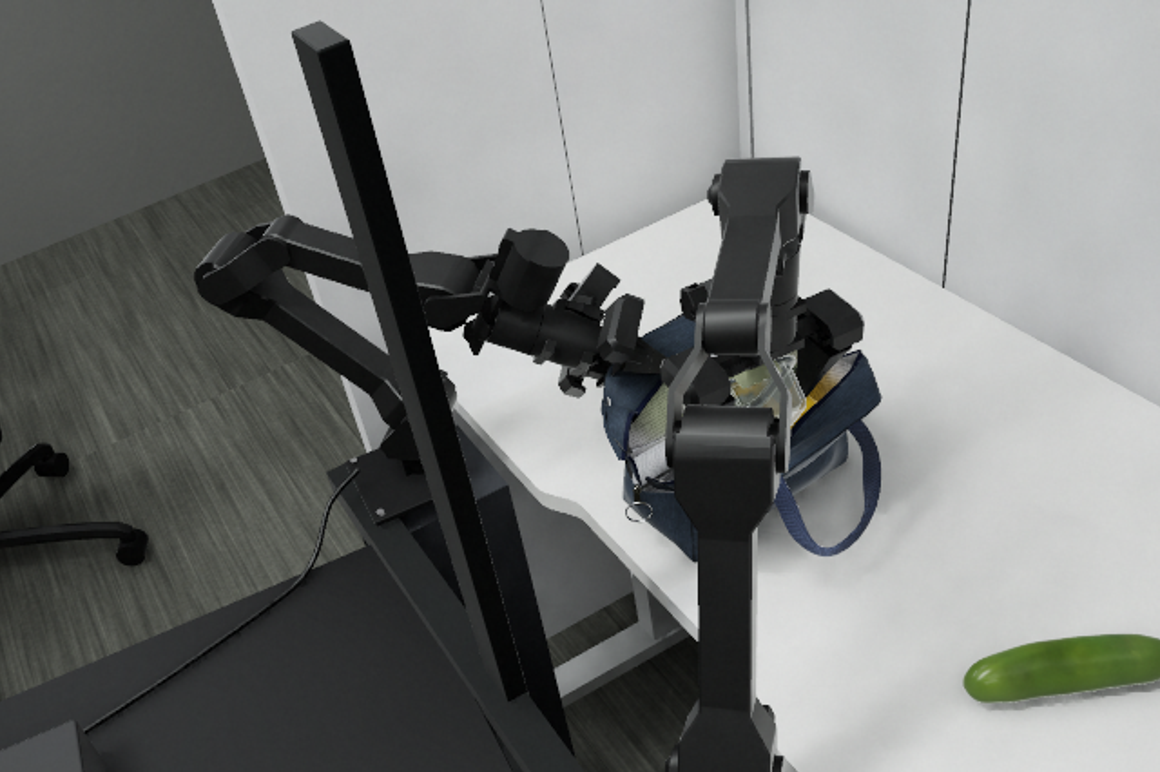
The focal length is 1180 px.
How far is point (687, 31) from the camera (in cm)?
163.2
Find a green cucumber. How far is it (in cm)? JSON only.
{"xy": [1034, 660], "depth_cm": 101.2}
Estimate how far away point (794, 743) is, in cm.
104.2
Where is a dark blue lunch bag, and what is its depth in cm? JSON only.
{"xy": [823, 426], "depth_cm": 115.5}
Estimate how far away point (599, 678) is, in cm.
204.1
